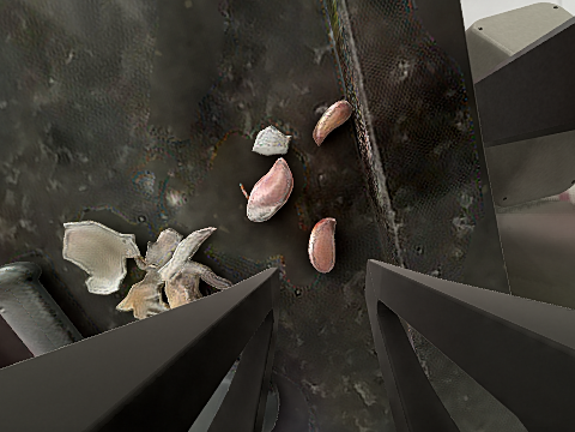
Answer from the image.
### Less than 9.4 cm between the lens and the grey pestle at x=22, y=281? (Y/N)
N

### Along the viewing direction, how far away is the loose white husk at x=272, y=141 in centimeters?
Roughly 12.0 cm from the viewpoint.

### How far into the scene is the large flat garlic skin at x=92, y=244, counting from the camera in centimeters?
About 14.1 cm from the camera.

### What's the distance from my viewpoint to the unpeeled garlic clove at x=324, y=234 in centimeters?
Maybe 11.4 cm.

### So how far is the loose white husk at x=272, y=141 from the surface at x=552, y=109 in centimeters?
Roughly 38.1 cm.

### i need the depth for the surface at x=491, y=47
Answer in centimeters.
Close to 49.2 cm.

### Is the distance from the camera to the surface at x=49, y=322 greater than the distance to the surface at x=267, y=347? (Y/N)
Y

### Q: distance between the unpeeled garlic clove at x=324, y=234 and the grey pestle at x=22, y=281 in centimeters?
About 15.6 cm.

